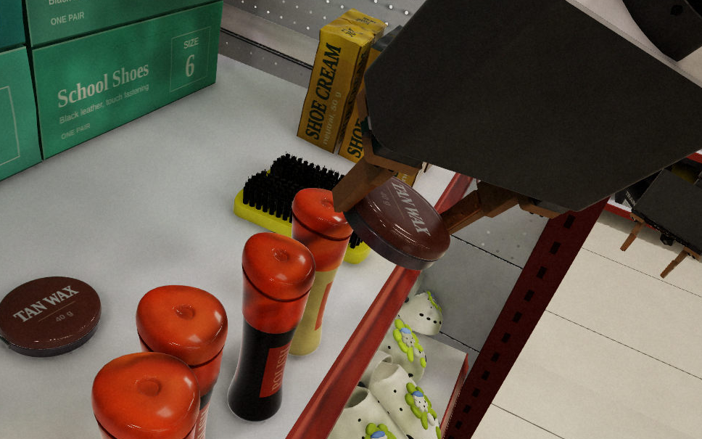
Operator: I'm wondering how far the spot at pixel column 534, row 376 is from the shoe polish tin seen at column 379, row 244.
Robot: 1.875 m.
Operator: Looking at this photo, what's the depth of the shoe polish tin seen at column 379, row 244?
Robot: 0.292 m.
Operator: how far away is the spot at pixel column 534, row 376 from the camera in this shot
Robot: 1.977 m.
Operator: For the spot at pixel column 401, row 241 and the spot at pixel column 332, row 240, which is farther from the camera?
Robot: The spot at pixel column 332, row 240.
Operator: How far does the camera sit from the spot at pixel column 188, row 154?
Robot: 0.638 m.
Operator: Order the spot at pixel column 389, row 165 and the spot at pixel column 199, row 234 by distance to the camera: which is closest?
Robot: The spot at pixel column 389, row 165.
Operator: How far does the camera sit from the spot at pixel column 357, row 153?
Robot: 0.696 m.
